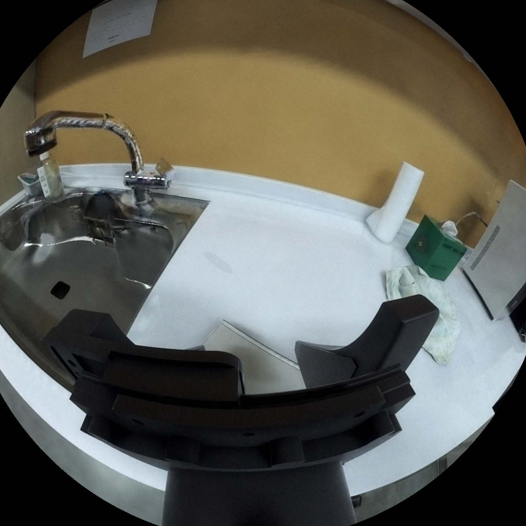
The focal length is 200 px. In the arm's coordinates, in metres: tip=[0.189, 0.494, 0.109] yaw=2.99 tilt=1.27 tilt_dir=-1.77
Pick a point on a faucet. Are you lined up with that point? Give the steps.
Faucet: at (69, 117)
Going straight down, the gripper lands at: (244, 364)
Error right in the image ≈ -0.319 m
Error up in the image ≈ 0.225 m
Image right, in the arm's axes = (cos(yaw), sin(yaw)) = (cos(2.99), sin(2.99)) = (-0.989, 0.151)
Image up, in the arm's axes = (-sin(yaw), cos(yaw)) = (-0.151, -0.989)
Move = error right · image right + error up · image up = -0.319 · (-0.989, 0.151) + 0.225 · (-0.151, -0.989) = (0.282, -0.271) m
Goal = tip + move = (0.189, 0.494) + (0.282, -0.271) = (0.471, 0.223) m
Length of the move = √(0.282² + (-0.271)²) = 0.391 m
Lined up (within 0.02 m)? 0.391 ≥ 0.02, so no
